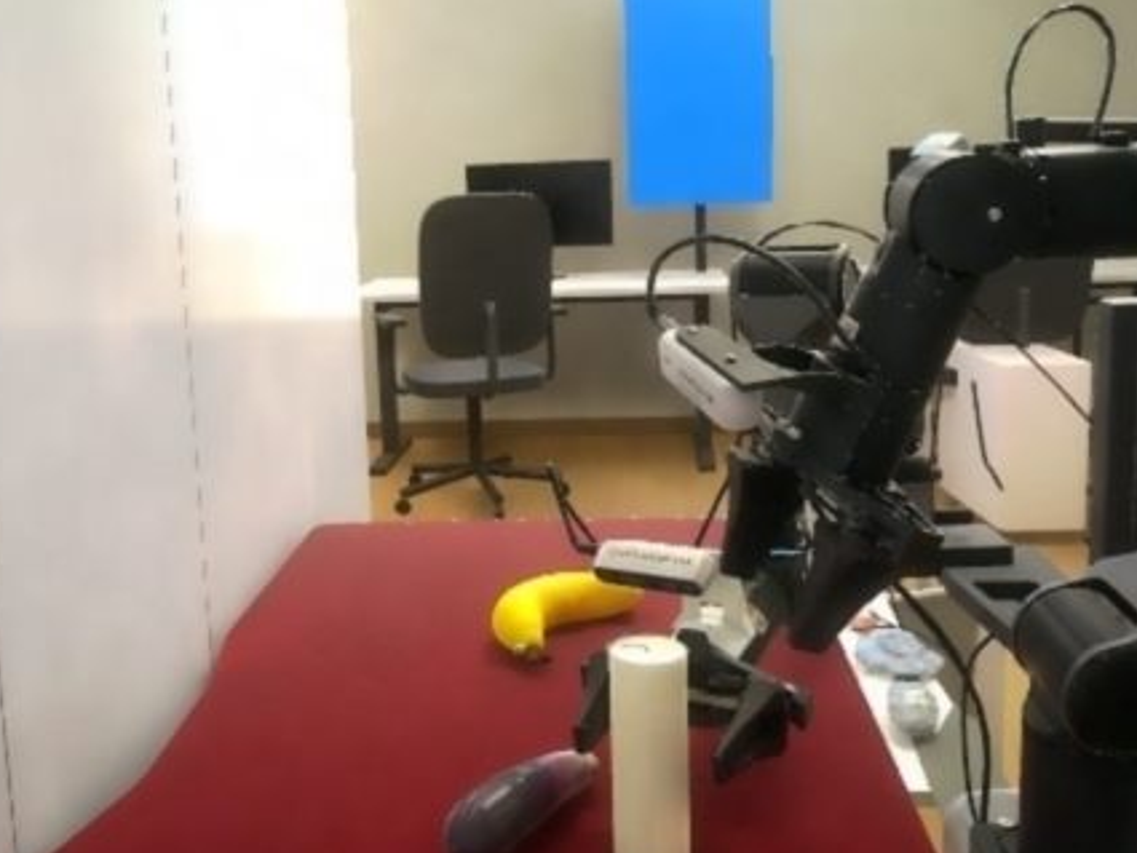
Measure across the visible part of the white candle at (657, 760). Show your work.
True span ≈ 4.7 cm
Opposite edges: (613, 761), (687, 760)
Apparent span = √((687 − 613)² + (761 − 760)²) = 74 px
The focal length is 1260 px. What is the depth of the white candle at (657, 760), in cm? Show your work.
Distance = focal length × true span ÷ apparent span = 1260 × 4.7 ÷ 74 = 80.0 cm
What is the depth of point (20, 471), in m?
0.860
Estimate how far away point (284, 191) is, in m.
1.555
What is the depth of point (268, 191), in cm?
148.4
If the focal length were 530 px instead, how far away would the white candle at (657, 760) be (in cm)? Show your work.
Distance = focal length × true span ÷ apparent span = 530 × 4.7 ÷ 74 = 33.7 cm
